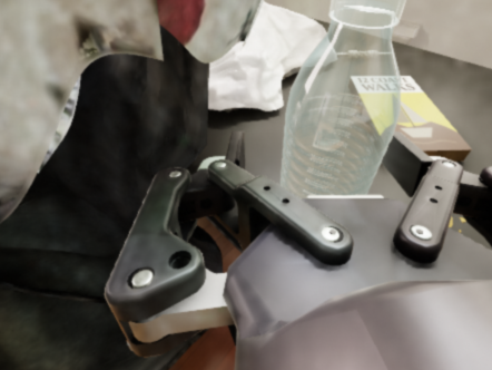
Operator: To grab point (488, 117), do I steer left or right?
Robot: right
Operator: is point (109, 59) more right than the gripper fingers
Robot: nope
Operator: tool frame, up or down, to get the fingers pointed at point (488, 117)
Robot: down
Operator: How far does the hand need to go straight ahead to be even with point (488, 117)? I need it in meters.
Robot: about 0.21 meters
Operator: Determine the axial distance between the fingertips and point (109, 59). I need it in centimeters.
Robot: about 10 centimeters
